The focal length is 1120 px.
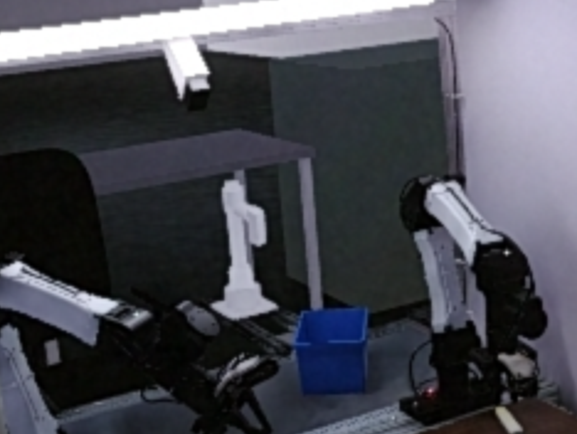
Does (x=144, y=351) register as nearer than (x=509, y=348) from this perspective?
Yes

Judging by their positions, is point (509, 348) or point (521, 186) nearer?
point (509, 348)

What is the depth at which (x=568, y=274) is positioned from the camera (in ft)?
6.987

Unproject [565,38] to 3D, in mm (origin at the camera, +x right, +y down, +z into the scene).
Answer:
(504, -325, 2017)

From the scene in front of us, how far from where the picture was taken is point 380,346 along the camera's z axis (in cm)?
251.5

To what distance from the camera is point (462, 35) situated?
229.2cm

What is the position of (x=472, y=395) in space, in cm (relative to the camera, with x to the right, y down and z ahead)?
(35.3, 34.4, 213.6)

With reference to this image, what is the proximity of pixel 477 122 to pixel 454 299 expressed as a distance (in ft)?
1.371

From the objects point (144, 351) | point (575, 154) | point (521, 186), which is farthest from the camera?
point (521, 186)

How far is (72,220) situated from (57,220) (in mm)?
45

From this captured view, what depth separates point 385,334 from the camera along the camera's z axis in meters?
2.591

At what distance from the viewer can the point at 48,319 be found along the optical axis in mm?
1670

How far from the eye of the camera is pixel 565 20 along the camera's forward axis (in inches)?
79.09

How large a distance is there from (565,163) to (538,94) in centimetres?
14.4

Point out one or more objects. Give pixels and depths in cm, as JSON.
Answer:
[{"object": "blue bin", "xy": [321, 339], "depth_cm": 244.0}]

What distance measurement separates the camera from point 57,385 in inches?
126.31

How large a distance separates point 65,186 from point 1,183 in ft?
0.614

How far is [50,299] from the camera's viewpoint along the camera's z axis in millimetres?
1660
